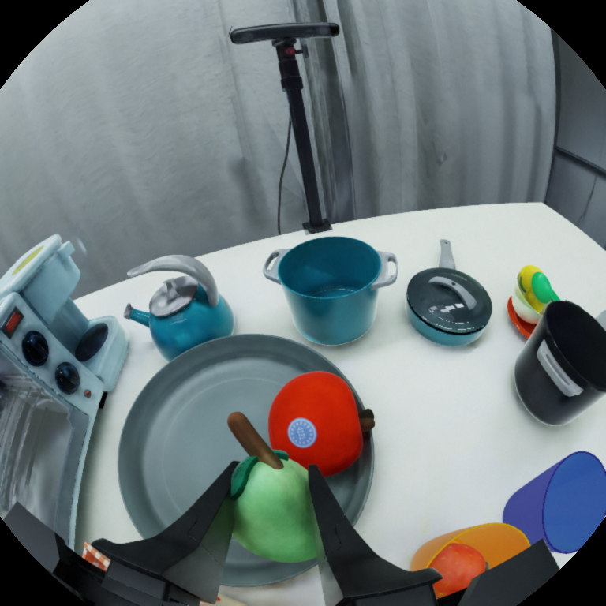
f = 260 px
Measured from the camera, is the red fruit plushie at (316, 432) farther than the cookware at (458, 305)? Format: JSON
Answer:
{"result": false}
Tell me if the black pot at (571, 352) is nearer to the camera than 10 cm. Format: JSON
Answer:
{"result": false}
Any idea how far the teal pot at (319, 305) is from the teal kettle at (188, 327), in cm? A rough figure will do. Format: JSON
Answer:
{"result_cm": 15}
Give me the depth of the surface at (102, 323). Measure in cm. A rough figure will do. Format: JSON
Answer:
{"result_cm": 33}
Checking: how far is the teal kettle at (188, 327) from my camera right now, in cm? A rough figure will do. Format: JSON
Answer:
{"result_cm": 27}
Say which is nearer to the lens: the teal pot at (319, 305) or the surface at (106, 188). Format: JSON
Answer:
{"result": "teal pot at (319, 305)"}
